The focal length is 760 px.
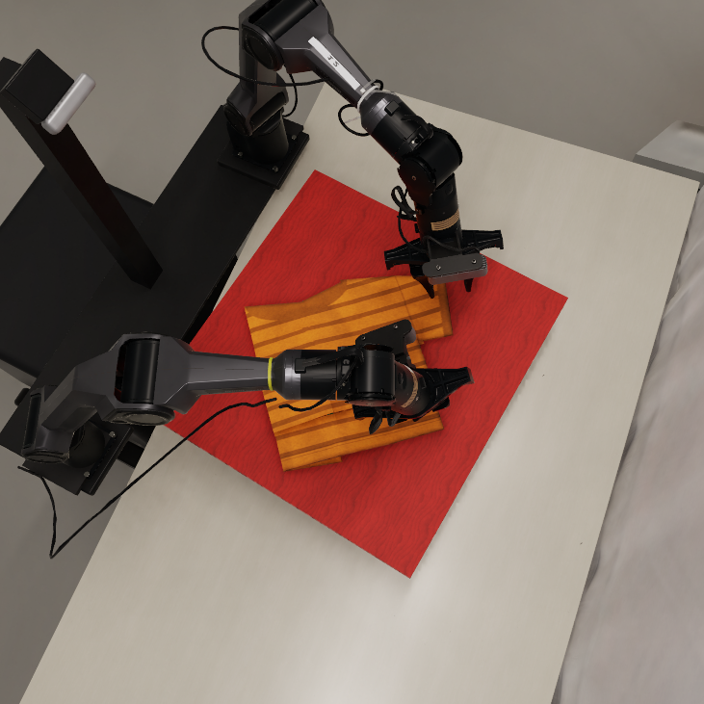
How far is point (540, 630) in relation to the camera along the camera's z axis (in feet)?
3.60

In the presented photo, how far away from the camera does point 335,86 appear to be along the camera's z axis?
0.94 metres

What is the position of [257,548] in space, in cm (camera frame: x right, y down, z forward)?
(-14.3, 29.7, 115.7)

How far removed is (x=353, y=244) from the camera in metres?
1.21

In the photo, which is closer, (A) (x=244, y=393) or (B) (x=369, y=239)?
(A) (x=244, y=393)

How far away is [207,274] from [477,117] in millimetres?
569

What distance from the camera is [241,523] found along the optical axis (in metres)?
1.17

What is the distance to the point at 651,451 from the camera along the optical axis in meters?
1.01

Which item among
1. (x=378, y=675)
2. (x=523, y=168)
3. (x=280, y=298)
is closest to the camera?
(x=378, y=675)

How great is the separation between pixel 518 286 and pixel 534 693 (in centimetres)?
58.9

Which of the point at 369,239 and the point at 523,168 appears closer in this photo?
the point at 369,239

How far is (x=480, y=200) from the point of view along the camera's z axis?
134.0cm

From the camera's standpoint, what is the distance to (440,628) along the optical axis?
3.622 ft

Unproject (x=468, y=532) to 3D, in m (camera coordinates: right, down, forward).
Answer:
(0.175, 0.271, 1.148)

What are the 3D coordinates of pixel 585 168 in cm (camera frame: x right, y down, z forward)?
(41.3, -32.6, 135.1)

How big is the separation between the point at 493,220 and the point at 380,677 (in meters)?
0.76

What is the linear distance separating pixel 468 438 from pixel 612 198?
0.54 meters

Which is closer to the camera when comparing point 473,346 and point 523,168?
point 473,346

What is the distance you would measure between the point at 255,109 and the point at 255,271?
25.3 cm

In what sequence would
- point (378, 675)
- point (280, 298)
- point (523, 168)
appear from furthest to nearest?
point (523, 168), point (280, 298), point (378, 675)

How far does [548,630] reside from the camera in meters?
1.09

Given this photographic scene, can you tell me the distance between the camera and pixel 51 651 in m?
1.12

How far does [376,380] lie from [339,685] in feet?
1.68
